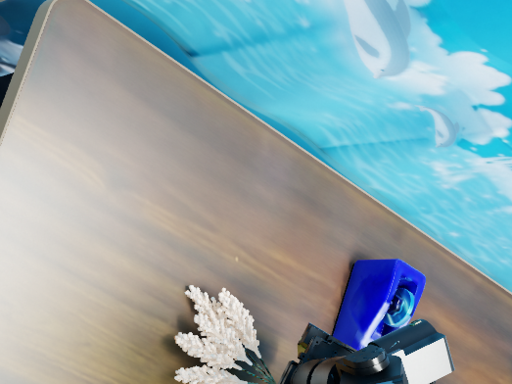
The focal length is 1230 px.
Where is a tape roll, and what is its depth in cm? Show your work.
Position in the image: (398, 303)
Endpoints: (391, 327), (409, 291)
Size in the image = √((409 − 391)² + (327 − 291)²) = 40 px
Real size ≈ 4.5 cm
Depth = focal length × real size / size in the image = 1230 × 4.5 / 40 = 138.4 cm
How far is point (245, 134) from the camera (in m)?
1.352
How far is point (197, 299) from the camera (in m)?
1.305
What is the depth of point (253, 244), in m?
1.365
